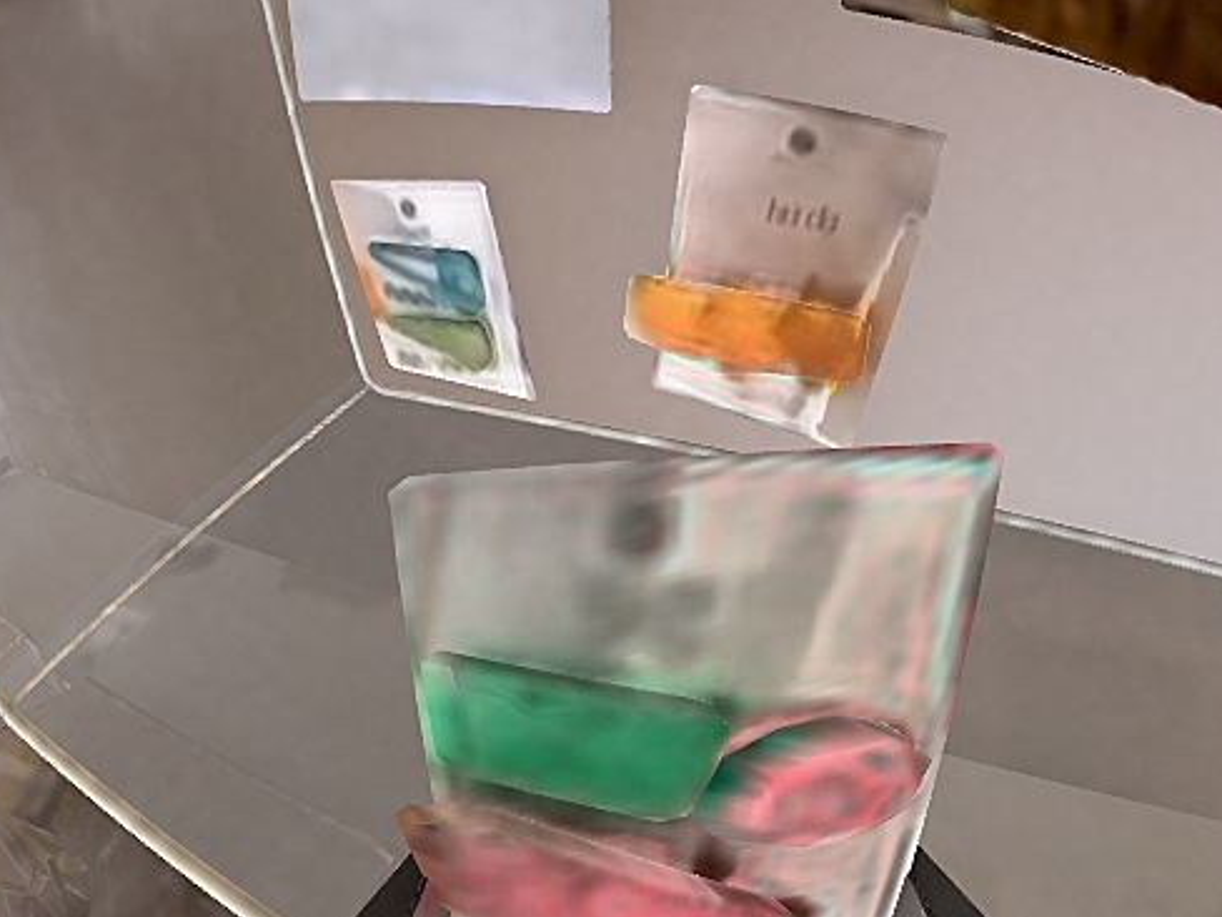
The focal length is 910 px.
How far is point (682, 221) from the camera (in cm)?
21.4
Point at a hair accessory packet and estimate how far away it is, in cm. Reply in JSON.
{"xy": [642, 700], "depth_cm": 8.6}
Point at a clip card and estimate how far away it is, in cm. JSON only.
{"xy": [837, 244], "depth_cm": 20.0}
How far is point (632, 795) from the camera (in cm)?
9.1
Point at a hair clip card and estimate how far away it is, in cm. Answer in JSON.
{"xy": [451, 334], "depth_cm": 27.0}
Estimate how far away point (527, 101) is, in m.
0.204
